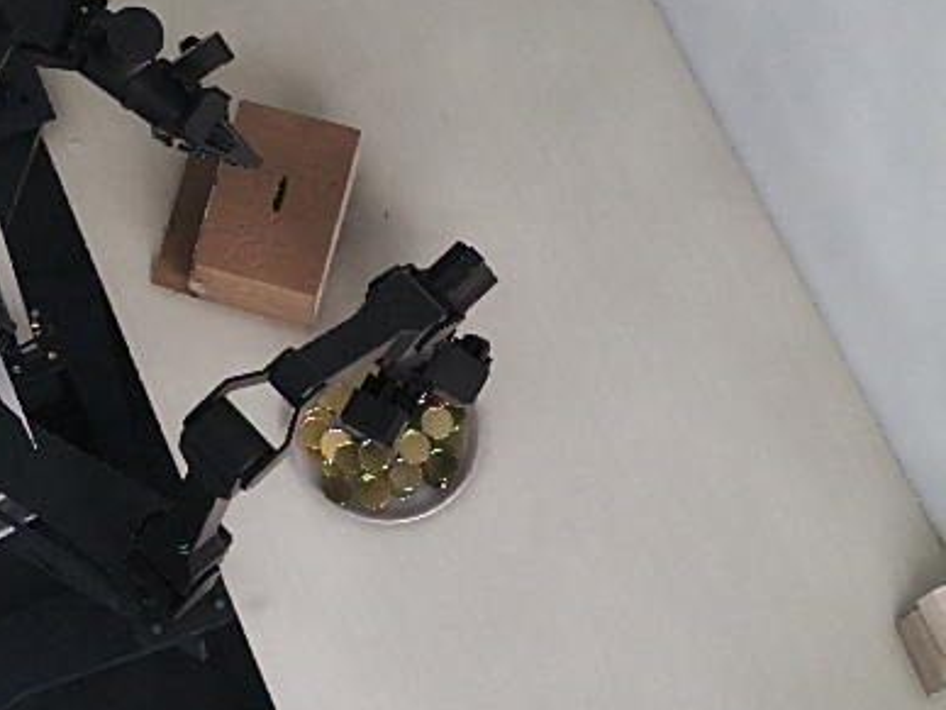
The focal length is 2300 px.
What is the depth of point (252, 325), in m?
2.48
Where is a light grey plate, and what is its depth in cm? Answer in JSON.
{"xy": [384, 513], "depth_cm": 239.8}
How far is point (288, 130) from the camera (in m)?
2.44
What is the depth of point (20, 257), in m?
3.31
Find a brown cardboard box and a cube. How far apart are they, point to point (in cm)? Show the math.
Brown cardboard box: pixel (245, 237), depth: about 240.5 cm
Cube: pixel (930, 659), depth: about 226.7 cm
Offset in the image plane: about 78.9 cm
Depth offset = 240.5 - 226.7 = 13.8 cm
Straight-line distance = sqrt(offset in the image plane^2 + depth offset^2) = sqrt(78.9^2 + 13.8^2) = 80.1 cm
